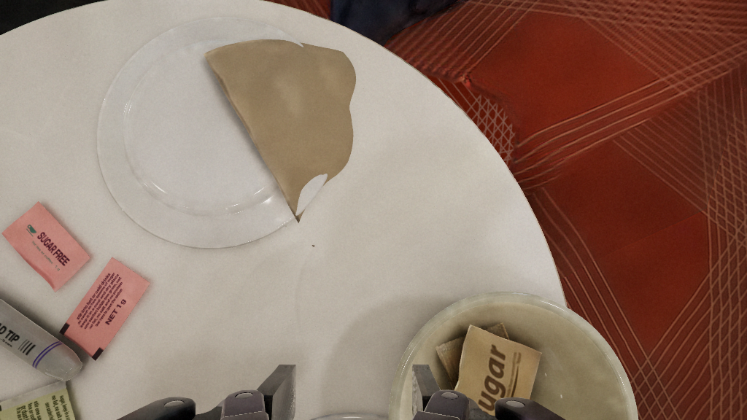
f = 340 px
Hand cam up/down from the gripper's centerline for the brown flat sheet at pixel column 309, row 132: up
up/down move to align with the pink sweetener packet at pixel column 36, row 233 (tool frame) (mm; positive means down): -75
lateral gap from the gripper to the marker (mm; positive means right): -230
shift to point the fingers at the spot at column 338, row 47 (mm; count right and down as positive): [-20, -227]
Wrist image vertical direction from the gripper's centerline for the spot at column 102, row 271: up
